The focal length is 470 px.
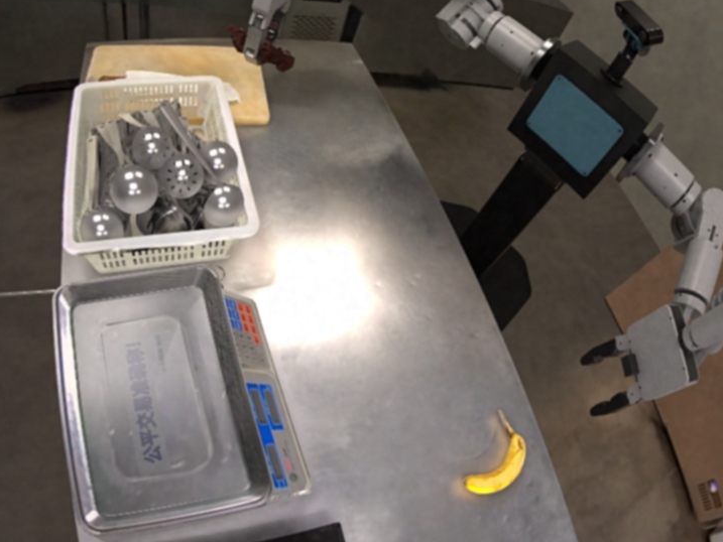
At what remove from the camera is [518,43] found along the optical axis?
3.485 ft

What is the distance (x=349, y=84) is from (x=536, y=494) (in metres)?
1.08

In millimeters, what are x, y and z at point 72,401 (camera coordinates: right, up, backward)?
(-350, -167, -483)

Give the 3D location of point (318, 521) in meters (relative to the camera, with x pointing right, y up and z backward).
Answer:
(-0.055, -0.375, -0.632)

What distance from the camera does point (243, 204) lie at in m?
0.73

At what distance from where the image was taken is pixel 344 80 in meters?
1.21

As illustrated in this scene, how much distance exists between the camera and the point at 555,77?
101.7 cm

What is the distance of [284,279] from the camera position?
83.1 centimetres

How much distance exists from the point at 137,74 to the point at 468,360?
0.95 metres

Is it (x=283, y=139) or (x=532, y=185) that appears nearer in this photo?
(x=283, y=139)

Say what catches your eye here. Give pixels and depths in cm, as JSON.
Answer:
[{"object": "silver rectangular tray", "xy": [190, 420], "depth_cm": 53.5}, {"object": "silver slotted ladle", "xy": [194, 187], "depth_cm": 70.1}, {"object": "yellow banana", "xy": [516, 462], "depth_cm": 74.2}, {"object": "white basket", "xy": [82, 98], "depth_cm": 76.9}, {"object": "silver solid ladle", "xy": [228, 195], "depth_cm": 69.8}]

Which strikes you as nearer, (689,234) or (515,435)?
(515,435)

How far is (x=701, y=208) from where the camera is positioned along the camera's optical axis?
0.92 meters

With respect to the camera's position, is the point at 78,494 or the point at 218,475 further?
the point at 218,475

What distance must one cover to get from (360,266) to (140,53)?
785mm

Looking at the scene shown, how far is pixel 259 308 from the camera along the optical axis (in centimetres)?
78.6

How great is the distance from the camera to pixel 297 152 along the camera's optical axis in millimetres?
1008

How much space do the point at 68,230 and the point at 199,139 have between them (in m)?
0.37
